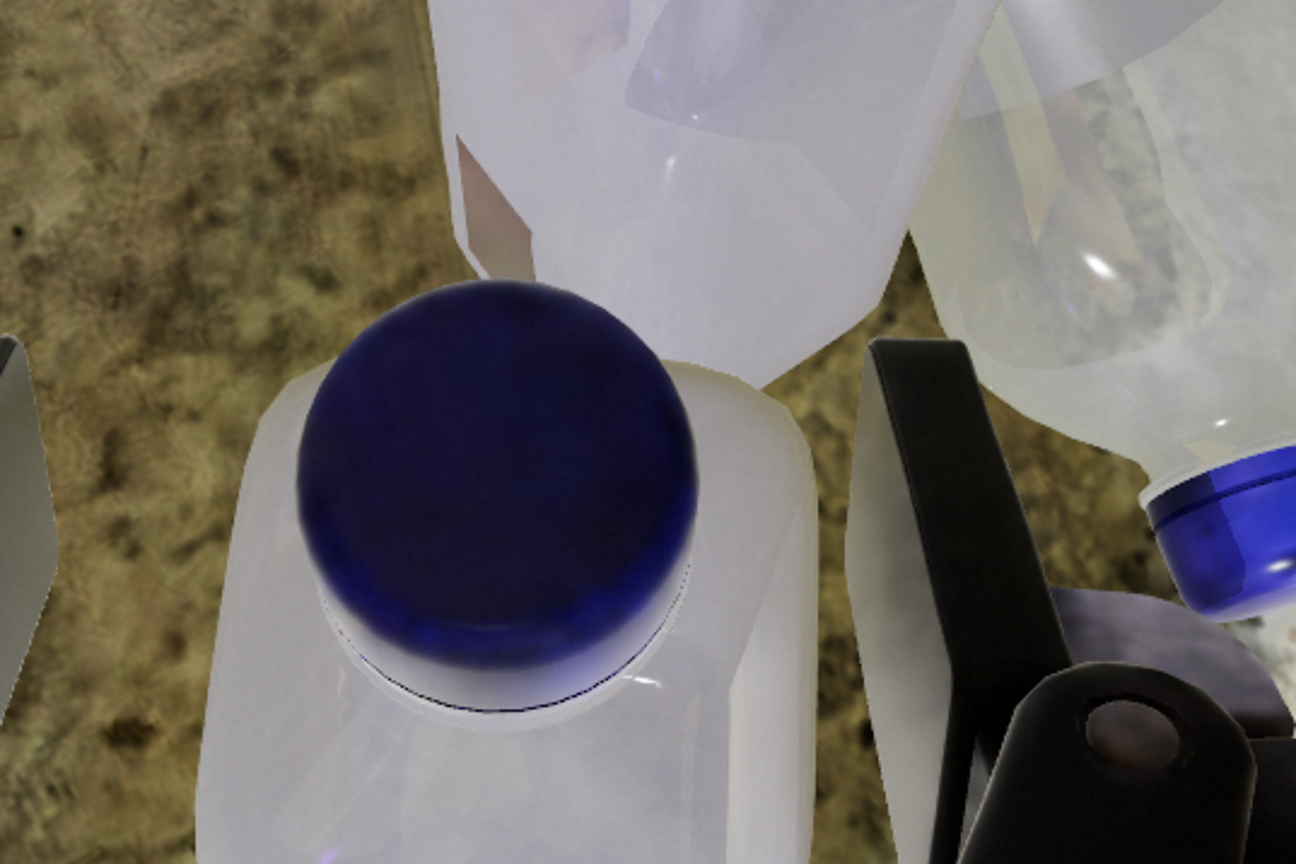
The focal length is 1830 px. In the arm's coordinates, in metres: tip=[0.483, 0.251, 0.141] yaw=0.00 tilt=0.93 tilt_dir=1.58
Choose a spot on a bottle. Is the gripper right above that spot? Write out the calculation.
Bottle: pixel (698, 80)
Going straight down, the gripper lands at: (504, 766)
Offset right in the image ≈ 0.024 m
Offset up in the image ≈ 0.054 m
Image right, in the arm's axes = (cos(yaw), sin(yaw)) = (cos(0.00), sin(0.00)) = (1.000, 0.000)
Image up, in the arm's axes = (-sin(yaw), cos(yaw)) = (0.000, 1.000)
Move = offset right · image right + offset up · image up = 0.024 · (1.000, 0.000) + 0.054 · (0.000, 1.000) = (0.024, 0.054) m
New position = tip + move = (0.483, 0.251) + (0.024, 0.054) = (0.507, 0.305) m
Distance to move = √(0.024² + 0.054²) = 0.059 m
Lined up (within 0.02 m)? 0.059 ≥ 0.02, so no
